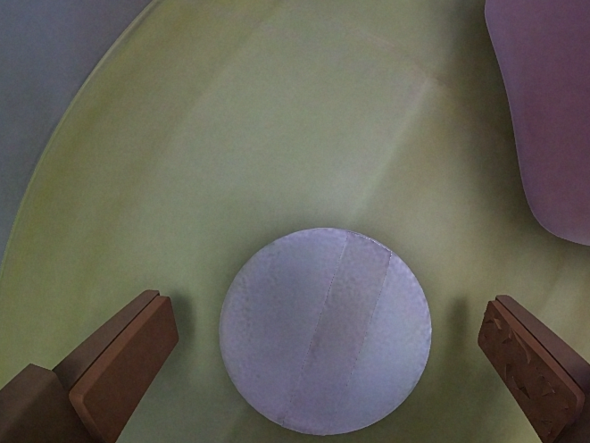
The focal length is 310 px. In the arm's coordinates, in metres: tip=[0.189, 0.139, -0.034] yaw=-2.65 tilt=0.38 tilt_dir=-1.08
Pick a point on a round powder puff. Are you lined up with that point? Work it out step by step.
Round powder puff: pixel (357, 320)
Spot straight below the gripper: (328, 319)
Gap right in the image ≈ 0.007 m
Gap up in the image ≈ 0.001 m
Image right, in the arm's axes = (cos(yaw), sin(yaw)) = (cos(-2.65), sin(-2.65)) = (-0.882, -0.472)
Image up, in the arm's axes = (-sin(yaw), cos(yaw)) = (0.472, -0.882)
Move = gap right × image right + gap up × image up = 0.007 × (-0.882, -0.472) + 0.001 × (0.472, -0.882) = (-0.006, -0.004) m
Goal = tip + move = (0.189, 0.139) + (-0.006, -0.004) = (0.183, 0.135) m
Length of the move = √((-0.006)² + (-0.004)²) = 0.007 m
Lined up (within 0.02 m)? 0.007 < 0.02, so yes
